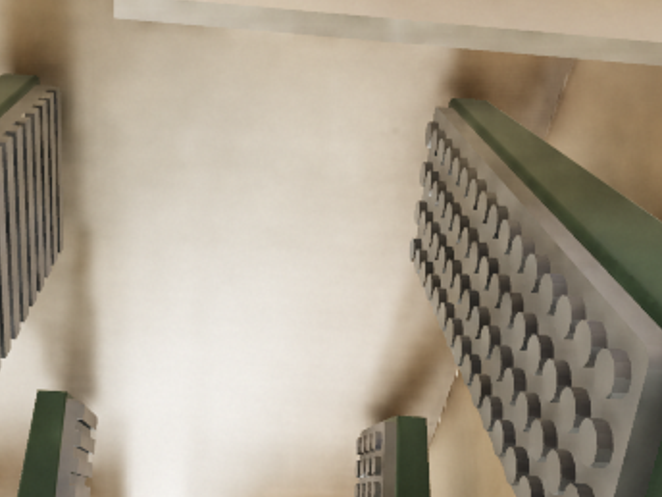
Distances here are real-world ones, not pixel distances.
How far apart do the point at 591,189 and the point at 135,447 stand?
11.7 centimetres

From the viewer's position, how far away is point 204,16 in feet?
0.166

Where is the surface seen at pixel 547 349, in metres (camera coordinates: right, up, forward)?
(0.016, -0.008, 0.071)

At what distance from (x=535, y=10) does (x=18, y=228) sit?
60mm

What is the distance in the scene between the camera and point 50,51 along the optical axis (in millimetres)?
111

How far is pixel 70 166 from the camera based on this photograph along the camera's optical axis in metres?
0.124

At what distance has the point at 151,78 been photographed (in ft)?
0.375

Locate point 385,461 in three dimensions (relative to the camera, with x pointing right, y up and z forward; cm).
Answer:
(0.9, -3.4, 14.7)

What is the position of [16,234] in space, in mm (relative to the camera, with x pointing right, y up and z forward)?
(-33, 2, 92)

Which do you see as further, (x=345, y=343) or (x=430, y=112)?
(x=345, y=343)

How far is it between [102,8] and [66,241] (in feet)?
0.133

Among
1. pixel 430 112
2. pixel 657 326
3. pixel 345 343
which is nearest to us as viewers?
pixel 657 326

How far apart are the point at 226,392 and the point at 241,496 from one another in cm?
3.7

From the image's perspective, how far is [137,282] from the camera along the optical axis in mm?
141

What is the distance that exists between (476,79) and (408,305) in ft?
0.140

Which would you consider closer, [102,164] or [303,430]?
[102,164]

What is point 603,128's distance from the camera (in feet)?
0.351

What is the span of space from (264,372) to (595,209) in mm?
90

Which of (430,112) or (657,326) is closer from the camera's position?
(657,326)

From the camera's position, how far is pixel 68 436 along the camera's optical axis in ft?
0.461

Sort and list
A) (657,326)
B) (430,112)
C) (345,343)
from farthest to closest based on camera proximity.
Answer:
(345,343), (430,112), (657,326)

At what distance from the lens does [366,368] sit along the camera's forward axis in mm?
158

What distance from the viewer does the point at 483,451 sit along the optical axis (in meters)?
0.144
